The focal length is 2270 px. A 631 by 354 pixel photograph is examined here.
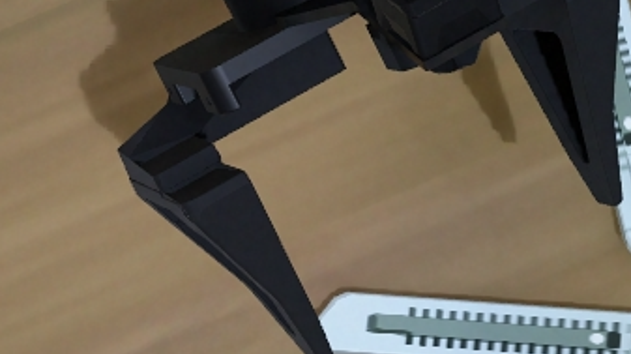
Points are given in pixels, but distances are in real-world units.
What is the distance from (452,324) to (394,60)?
181mm

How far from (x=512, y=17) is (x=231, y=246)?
125 mm

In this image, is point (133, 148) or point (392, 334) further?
point (392, 334)

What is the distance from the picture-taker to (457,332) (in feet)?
2.62

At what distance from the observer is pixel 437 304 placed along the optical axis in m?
0.80

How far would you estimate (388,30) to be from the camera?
58.4cm

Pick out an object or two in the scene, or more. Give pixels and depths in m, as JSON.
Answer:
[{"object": "white utility knife", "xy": [457, 323], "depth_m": 0.800}]

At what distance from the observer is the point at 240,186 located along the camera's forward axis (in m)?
0.62

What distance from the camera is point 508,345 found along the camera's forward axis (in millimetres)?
795

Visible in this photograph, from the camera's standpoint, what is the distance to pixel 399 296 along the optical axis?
0.81 metres

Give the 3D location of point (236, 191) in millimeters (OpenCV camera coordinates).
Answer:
(-22, 4, 625)

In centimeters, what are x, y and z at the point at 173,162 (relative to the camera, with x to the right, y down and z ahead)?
(-4.0, -0.4, 64.7)

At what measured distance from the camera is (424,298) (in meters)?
0.81

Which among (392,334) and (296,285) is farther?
(392,334)

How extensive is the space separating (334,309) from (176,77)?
178mm

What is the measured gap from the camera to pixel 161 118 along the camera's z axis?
676mm

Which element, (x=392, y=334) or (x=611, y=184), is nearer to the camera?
(x=611, y=184)
